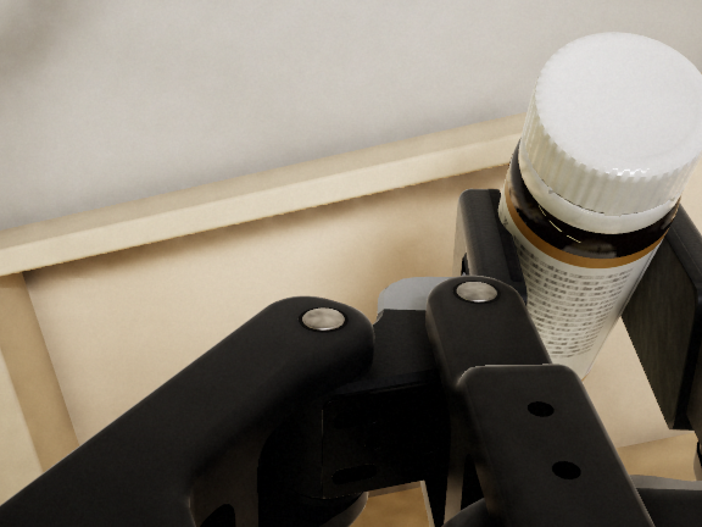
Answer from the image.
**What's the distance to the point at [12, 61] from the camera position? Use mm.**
226 millimetres

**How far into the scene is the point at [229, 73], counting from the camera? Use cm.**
22.6 centimetres

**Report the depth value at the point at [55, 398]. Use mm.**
240 millimetres

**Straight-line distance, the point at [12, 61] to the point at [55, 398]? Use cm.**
7.7 centimetres

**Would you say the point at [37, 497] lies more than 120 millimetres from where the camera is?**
No

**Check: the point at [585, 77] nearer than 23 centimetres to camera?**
Yes

